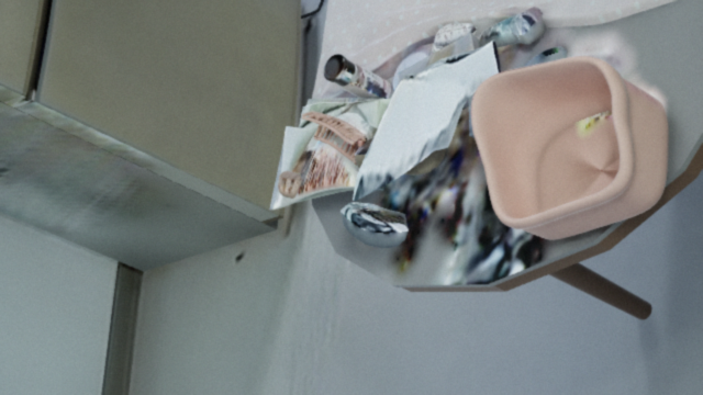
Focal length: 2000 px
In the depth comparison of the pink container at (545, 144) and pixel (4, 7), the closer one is the pink container at (545, 144).
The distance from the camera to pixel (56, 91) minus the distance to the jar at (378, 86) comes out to 0.8 meters.
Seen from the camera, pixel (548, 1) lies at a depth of 2.9 meters.
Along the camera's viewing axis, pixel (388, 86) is 3.0 meters out.
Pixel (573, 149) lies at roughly 2.7 meters from the camera.
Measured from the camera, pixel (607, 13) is 2.8 meters away.
